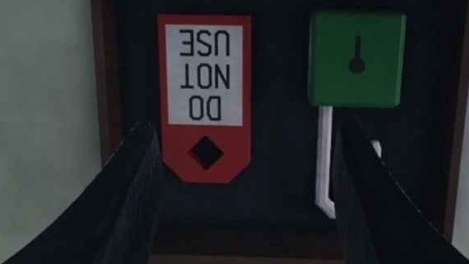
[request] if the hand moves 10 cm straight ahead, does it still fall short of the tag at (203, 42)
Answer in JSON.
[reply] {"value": false}
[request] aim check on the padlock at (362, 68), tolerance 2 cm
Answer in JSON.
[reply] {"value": false}
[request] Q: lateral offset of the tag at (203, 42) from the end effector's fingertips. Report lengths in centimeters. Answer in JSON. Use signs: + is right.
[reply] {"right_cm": -1.9}
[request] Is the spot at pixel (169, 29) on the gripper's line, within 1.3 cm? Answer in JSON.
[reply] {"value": false}
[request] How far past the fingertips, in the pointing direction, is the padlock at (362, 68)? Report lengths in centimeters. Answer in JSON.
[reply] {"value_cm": 4.4}
